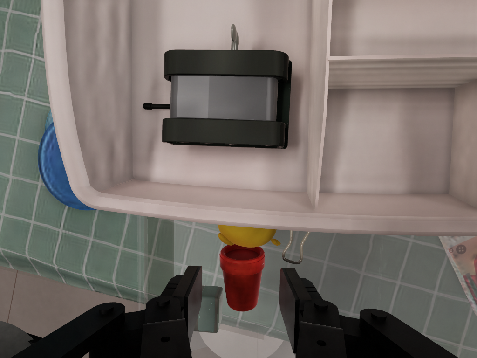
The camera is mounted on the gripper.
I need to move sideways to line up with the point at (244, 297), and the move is 2 mm right.
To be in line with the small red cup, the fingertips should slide 3 mm left.
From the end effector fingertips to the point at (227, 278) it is 20 mm.
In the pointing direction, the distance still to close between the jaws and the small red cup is 13 mm.
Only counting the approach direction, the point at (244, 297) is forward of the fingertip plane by 17 mm.
